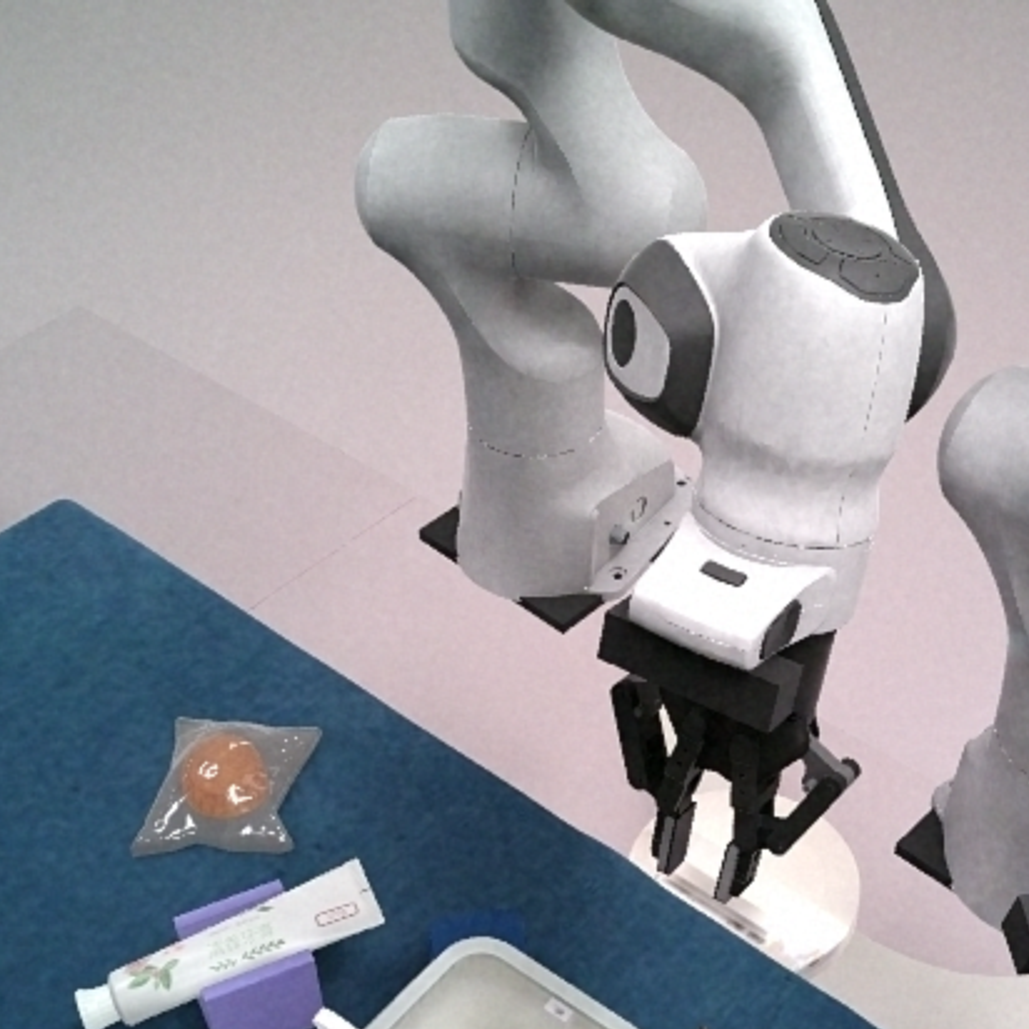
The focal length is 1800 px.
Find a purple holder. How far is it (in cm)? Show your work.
Pixel: (260, 992)
Edges: (210, 1026), (319, 985)
Apparent span = √((319 - 210)² + (1026 - 985)²) = 116 px
Real span ≈ 7.2 cm
Distance from the camera = focal length · real span / apparent span = 1800 · 7.2 / 116 = 111.7 cm
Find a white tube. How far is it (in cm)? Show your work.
Pixel: (345, 907)
Edges: (112, 1002), (372, 889)
Apparent span = √((372 - 112)² + (1002 - 889)²) = 283 px
Real span ≈ 17.5 cm
Distance from the camera = focal length · real span / apparent span = 1800 · 17.5 / 283 = 111.3 cm
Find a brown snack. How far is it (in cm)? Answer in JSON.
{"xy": [223, 810], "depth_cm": 129.1}
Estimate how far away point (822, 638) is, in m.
0.849
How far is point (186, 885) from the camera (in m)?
1.267
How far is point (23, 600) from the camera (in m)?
1.477
